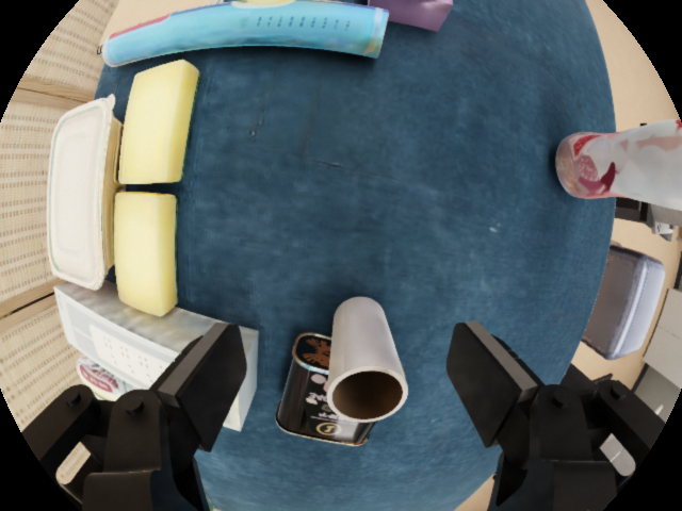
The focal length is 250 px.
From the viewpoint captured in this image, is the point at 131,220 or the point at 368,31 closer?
the point at 368,31

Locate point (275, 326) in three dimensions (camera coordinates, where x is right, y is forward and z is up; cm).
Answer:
(-6.1, 22.2, -6.6)

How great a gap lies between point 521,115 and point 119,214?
0.390 m

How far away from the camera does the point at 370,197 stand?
0.196 metres

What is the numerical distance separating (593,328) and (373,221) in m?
0.494

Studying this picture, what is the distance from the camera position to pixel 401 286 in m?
0.213

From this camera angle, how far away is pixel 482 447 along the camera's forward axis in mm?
275

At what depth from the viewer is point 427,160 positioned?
0.619ft

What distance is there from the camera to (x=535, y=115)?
0.568 ft

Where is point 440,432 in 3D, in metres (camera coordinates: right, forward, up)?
(0.133, 0.259, -0.236)

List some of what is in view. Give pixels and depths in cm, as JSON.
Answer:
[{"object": "yellow sponge", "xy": [153, 112], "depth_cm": 14.5}, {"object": "cardboard tube", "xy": [382, 390], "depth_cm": 15.0}, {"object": "long blue roll", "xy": [346, 21], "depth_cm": 12.5}]

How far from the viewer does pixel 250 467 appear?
28.5 cm

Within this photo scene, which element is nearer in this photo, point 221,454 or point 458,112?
point 458,112

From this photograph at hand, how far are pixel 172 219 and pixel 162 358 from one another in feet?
0.389

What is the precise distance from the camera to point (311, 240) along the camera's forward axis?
204mm

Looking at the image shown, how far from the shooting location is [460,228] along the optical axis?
20.1 centimetres

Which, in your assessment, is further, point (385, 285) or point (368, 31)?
point (385, 285)

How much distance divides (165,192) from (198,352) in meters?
0.208
